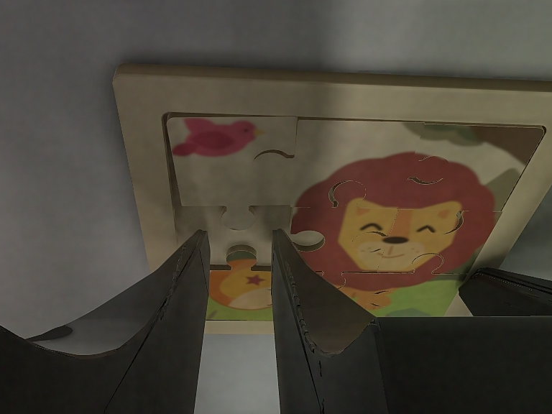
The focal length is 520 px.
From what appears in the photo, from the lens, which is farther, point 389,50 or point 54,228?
point 54,228

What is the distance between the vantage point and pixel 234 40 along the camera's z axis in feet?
0.363

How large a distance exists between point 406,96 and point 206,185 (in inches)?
2.12

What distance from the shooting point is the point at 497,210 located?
14.5 cm

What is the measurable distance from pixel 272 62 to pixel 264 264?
0.232 ft

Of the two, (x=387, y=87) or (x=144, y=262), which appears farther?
(x=144, y=262)

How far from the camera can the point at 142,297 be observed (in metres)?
0.094

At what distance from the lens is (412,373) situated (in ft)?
0.108

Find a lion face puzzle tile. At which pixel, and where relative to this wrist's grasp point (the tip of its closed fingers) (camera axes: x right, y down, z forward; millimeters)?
(465,249), offset (68, 8, 13)

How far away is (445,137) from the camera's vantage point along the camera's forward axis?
12.5 cm

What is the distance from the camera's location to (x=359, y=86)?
0.114 meters

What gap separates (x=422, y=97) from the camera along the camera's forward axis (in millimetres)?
116

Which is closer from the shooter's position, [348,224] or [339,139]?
[339,139]

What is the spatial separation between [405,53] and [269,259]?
0.250 feet

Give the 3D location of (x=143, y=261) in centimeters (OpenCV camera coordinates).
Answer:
(-4.2, 1.7, 16.7)

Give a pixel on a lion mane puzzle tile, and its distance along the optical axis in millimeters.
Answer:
(465,148), 128 millimeters

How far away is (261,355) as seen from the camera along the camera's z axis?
21.6 cm

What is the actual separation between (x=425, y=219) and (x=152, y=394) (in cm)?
9.2

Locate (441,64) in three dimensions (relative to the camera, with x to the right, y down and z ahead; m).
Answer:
(0.037, -0.032, 0.116)
